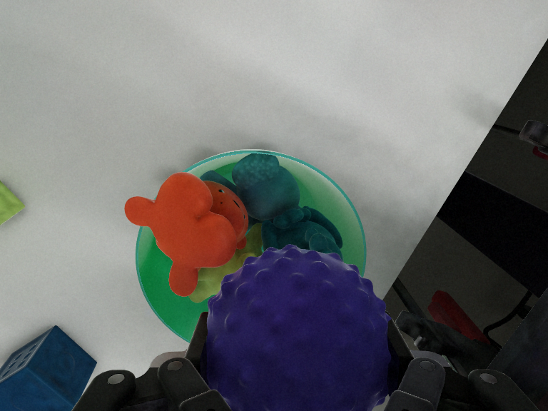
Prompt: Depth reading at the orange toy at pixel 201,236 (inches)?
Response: 8.5

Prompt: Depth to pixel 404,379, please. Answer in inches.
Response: 5.1

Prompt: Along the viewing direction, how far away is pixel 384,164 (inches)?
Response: 13.0

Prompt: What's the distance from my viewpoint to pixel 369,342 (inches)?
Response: 5.8

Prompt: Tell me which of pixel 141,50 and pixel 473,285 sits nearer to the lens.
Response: pixel 141,50

